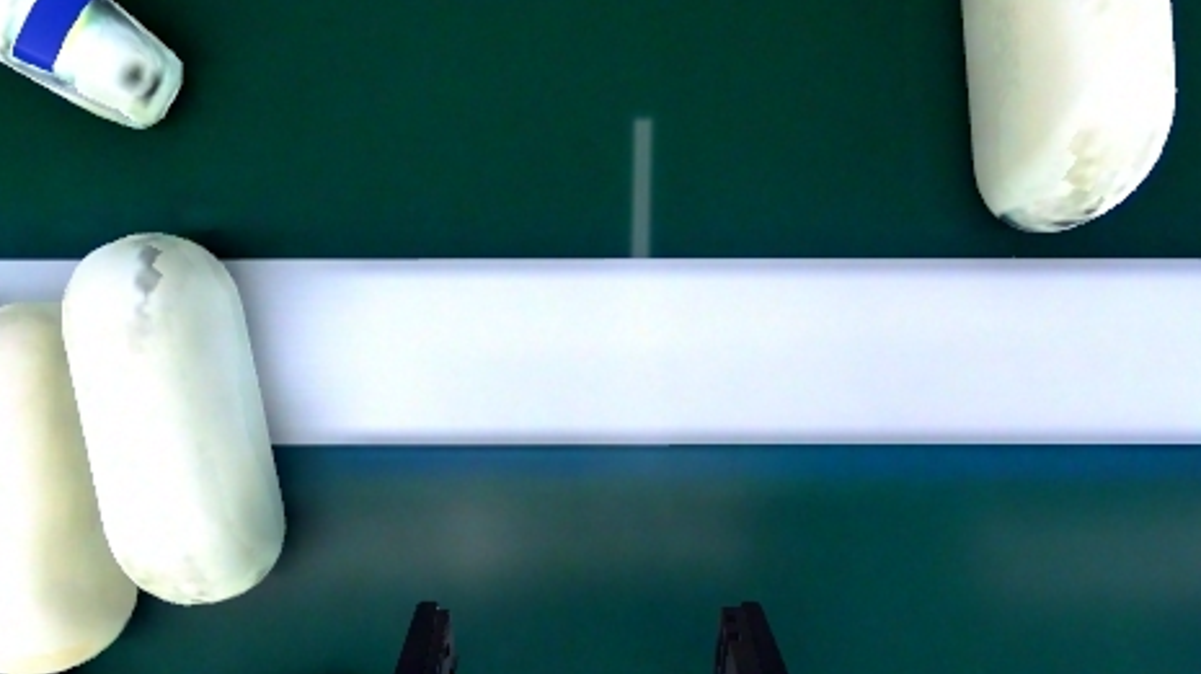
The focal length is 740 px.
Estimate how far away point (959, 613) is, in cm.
20.9
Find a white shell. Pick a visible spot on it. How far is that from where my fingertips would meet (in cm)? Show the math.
Where the fingertips would meet: at (588, 636), depth: about 13.7 cm
White shell: at (125, 298), depth: about 16.5 cm
Forward = object depth - fingertip depth = 16.5 - 13.7 = 2.8 cm
Right of the fingertips: about -10.3 cm
Down from the fingertips: about -6.7 cm
Straight-line distance = sqrt(forward^2 + right^2 + down^2) = sqrt(2.8^2 + (-10.3)^2 + (-6.7)^2) = 12.6 cm
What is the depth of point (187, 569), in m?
0.171
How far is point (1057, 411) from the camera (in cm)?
20.7
